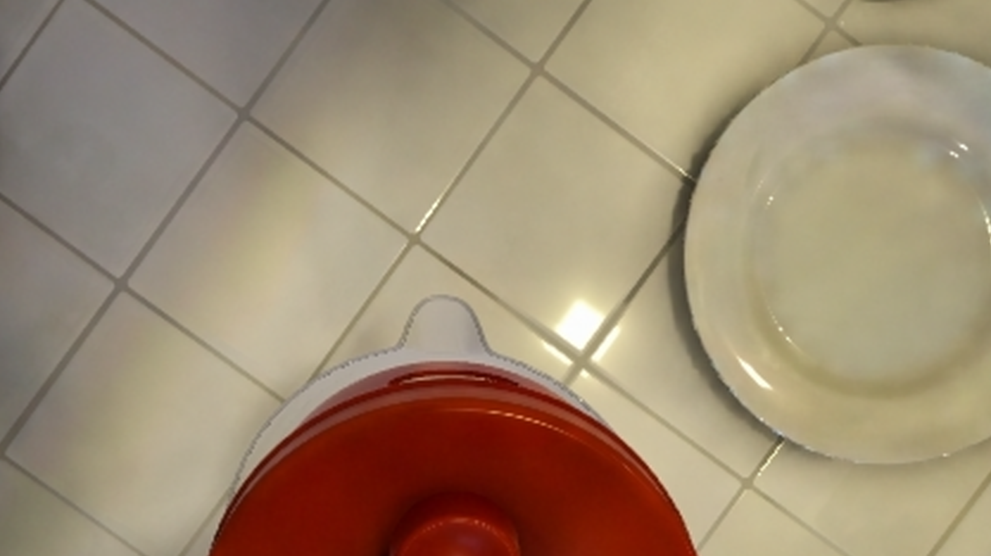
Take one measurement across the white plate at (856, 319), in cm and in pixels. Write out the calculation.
Actual size ~ 21.2 cm
Edges: (889, 43), (889, 462)
Size in pixels = 462 - 43 = 419 px
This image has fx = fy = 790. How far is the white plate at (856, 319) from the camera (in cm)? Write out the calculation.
Distance from the camera = focal length * actual size / size in pixels = 790 * 21.2 / 419 = 40.0 cm
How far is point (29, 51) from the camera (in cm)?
41.9
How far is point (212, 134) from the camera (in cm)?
42.1
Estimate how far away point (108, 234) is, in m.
0.42
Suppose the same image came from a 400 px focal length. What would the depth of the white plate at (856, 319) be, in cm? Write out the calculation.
Distance from the camera = focal length * actual size / size in pixels = 400 * 21.2 / 419 = 20.2 cm
